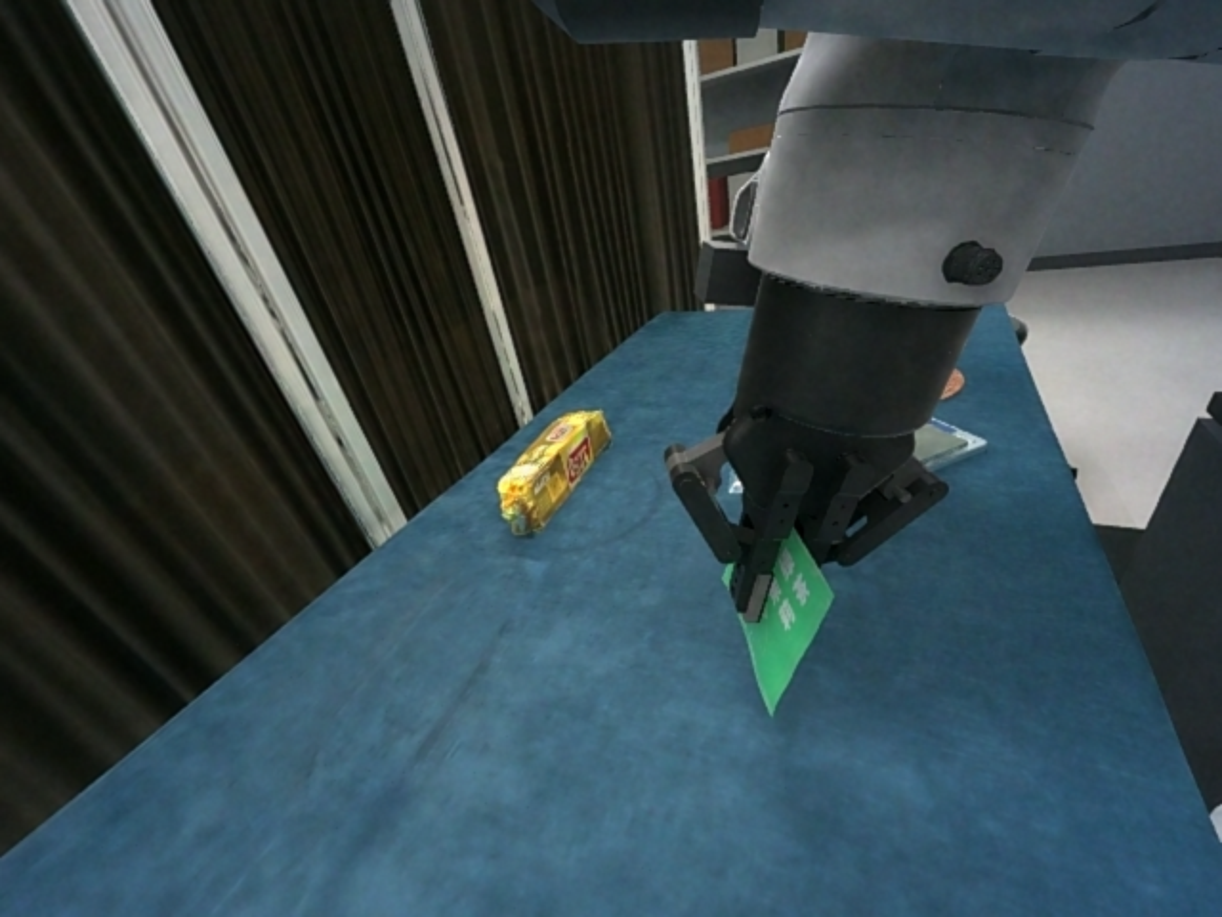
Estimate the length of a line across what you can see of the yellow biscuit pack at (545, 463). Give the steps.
True size: about 6.6 cm
Edge pixels: (528, 449), (576, 487)
Size in the image = sqrt((576 - 528)^2 + (487 - 449)^2) = 61 px
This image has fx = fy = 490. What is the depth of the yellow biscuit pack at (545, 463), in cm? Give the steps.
Distance = focal length * true size / size in the image = 490 * 6.6 / 61 = 53.0 cm
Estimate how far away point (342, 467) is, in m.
0.57
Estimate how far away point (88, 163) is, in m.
0.37
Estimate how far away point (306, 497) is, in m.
0.54
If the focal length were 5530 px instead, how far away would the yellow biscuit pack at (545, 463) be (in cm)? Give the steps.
Distance = focal length * true size / size in the image = 5530 * 6.6 / 61 = 598.3 cm
